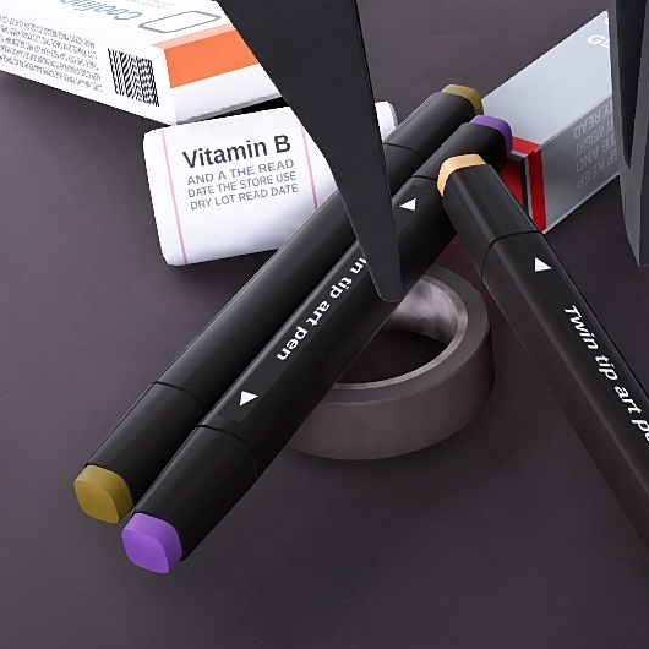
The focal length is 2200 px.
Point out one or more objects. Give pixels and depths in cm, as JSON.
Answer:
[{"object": "black marker", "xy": [560, 336], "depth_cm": 45.2}]

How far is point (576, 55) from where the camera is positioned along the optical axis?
56.1 centimetres

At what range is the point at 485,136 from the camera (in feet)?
1.688

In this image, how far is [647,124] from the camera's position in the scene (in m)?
0.320

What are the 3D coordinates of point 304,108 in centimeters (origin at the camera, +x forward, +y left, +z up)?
(30.7, 0.3, 3.0)

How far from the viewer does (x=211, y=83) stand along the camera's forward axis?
0.547 meters

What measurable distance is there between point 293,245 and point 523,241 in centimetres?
5.4

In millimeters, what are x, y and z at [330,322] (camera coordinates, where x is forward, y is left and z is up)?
(468, -1, 0)

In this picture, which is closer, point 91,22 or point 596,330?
point 596,330

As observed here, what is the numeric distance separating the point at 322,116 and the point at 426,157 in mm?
206

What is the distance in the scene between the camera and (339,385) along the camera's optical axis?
47.4cm

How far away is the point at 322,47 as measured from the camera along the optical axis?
299mm

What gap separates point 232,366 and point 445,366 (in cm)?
4.7

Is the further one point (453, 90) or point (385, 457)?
point (453, 90)

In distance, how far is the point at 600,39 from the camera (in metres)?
0.566

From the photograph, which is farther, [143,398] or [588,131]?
[588,131]

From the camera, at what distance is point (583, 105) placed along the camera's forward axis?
540 mm
